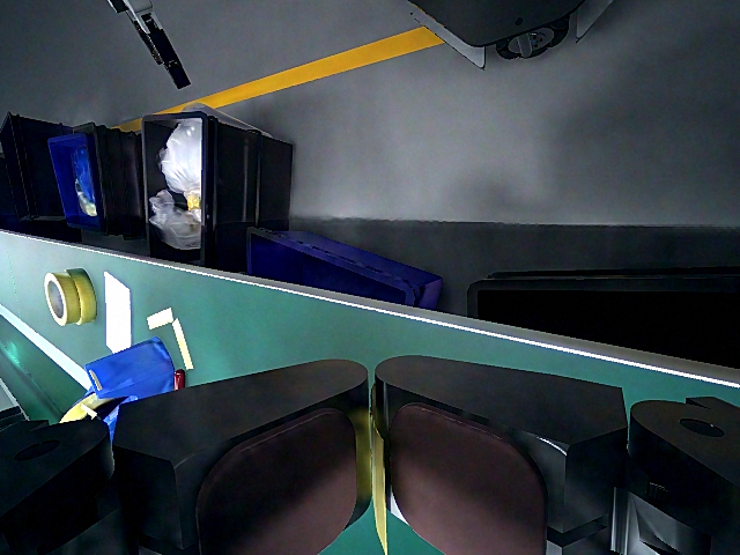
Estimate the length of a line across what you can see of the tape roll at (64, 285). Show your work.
Actual size ≈ 10.1 cm
Edges: (57, 271), (68, 324)
Size in the image = √((68 - 57)² + (324 - 271)²) = 54 px
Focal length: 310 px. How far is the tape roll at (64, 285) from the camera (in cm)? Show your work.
Depth = focal length · actual size / size in the image = 310 · 10.1 / 54 = 58.0 cm
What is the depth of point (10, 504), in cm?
3.9
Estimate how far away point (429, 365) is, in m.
0.081
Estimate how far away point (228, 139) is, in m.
1.027
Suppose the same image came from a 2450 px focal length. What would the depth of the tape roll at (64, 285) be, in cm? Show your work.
Depth = focal length · actual size / size in the image = 2450 · 10.1 / 54 = 458.2 cm
